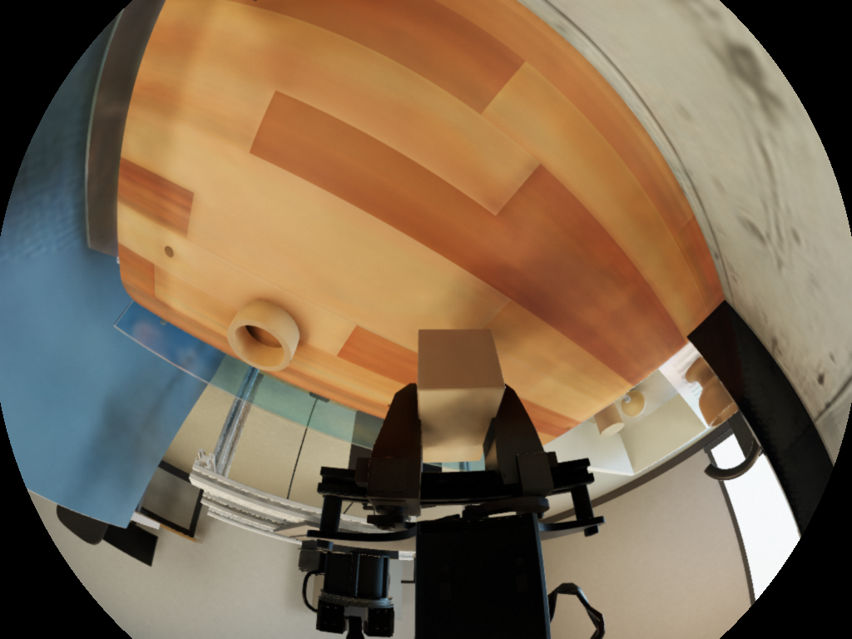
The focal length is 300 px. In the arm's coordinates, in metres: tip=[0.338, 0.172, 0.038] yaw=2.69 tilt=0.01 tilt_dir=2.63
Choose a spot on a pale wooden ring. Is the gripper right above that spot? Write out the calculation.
Pale wooden ring: pixel (269, 319)
Going straight down, the gripper lands at: (446, 324)
Error right in the picture ≈ -0.093 m
Error up in the picture ≈ 0.015 m
Picture right, in the arm's axes = (cos(yaw), sin(yaw)) = (cos(2.69), sin(2.69)) = (-0.900, 0.436)
Picture up, in the arm's axes = (-sin(yaw), cos(yaw)) = (-0.436, -0.900)
Move = error right × picture right + error up × picture up = -0.093 × (-0.900, 0.436) + 0.015 × (-0.436, -0.900) = (0.077, -0.054) m
Goal = tip + move = (0.338, 0.172) + (0.077, -0.054) = (0.415, 0.118) m
Distance to move = √(0.077² + (-0.054)²) = 0.094 m
Lined up (within 0.02 m)? 0.094 ≥ 0.02, so no
